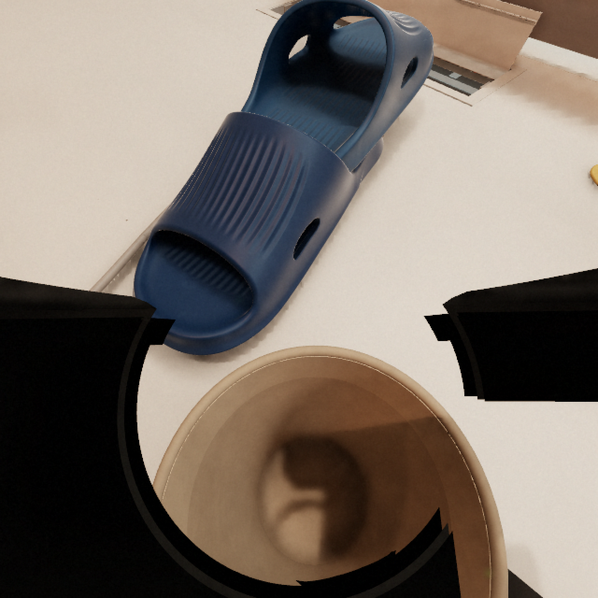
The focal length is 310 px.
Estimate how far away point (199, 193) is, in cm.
19.5
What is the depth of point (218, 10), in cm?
50.1
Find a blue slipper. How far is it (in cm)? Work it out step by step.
Pixel: (302, 186)
Edge pixels: (166, 345), (306, 133)
Apparent size = sqrt((306 - 166)^2 + (345 - 133)^2) = 254 px
Real size: about 14.9 cm
Depth = focal length * real size / apparent size = 310 * 14.9 / 254 = 18.2 cm
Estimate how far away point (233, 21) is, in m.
0.477
